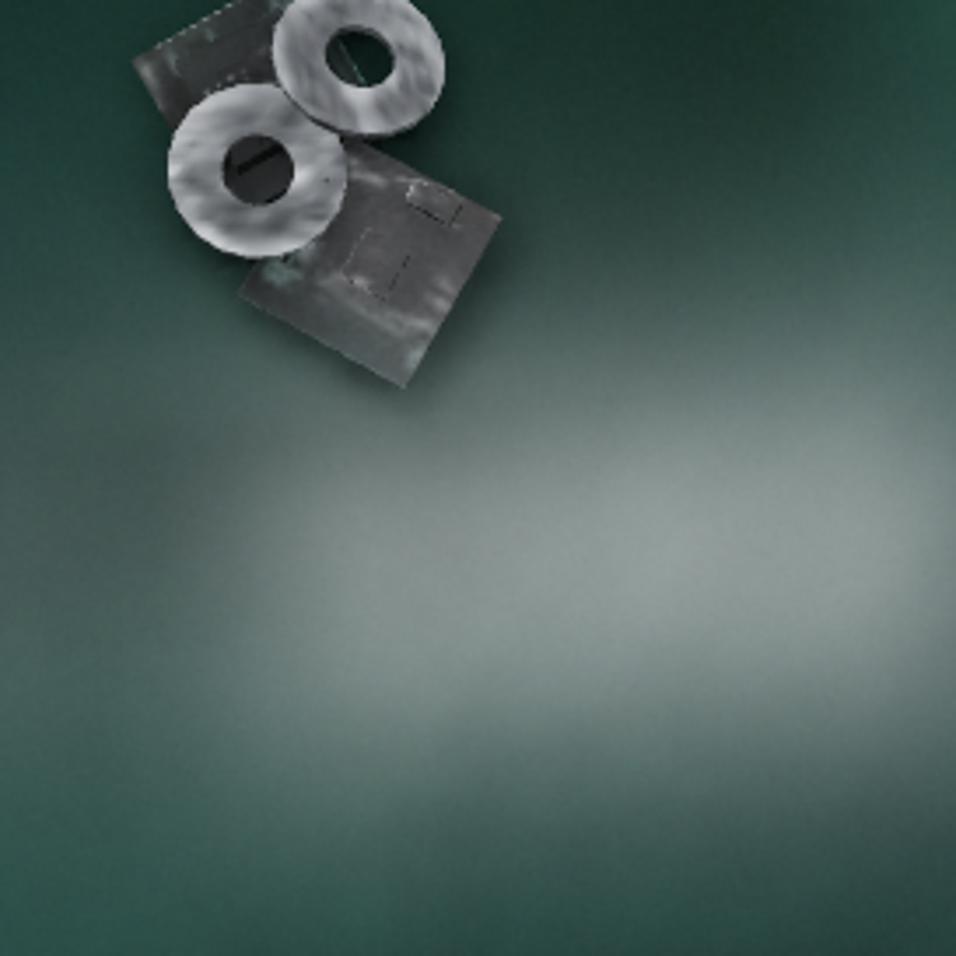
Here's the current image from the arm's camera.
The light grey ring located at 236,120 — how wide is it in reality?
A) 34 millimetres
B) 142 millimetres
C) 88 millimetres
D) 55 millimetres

A

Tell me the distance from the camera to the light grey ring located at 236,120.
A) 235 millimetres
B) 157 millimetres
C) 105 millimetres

A

